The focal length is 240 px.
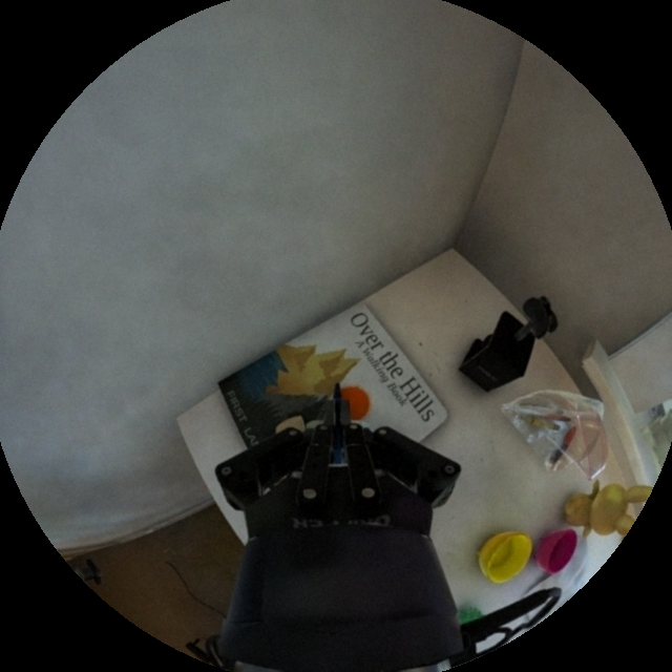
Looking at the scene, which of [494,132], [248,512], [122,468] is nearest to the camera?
[248,512]

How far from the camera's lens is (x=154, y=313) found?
4.93 inches

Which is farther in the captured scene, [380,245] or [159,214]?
[380,245]

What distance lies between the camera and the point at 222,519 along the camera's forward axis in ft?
3.230

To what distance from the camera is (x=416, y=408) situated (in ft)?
0.720

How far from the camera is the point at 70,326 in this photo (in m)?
0.081

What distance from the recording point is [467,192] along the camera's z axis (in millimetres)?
239

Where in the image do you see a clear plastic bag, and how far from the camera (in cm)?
(541,419), 19.5 cm

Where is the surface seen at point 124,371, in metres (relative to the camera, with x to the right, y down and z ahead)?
(-0.162, 0.027, 0.135)

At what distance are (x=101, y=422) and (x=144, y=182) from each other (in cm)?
22.1

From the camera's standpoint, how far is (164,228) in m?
0.093

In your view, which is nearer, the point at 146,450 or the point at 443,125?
the point at 443,125

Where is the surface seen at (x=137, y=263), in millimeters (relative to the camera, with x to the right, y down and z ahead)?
(-106, -39, 94)

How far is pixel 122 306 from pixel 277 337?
0.156 meters

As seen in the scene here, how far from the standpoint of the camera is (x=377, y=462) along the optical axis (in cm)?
13.6

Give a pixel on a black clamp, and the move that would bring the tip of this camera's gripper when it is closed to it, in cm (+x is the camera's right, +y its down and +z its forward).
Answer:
(499, 350), offset (14.6, -4.7, -0.4)

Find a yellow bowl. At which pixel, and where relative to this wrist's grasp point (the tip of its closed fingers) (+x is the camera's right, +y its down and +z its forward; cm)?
(499, 552), offset (17.7, 17.7, -4.5)

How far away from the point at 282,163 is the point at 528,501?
39.0 centimetres

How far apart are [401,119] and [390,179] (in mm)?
52

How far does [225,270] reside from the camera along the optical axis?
0.463ft
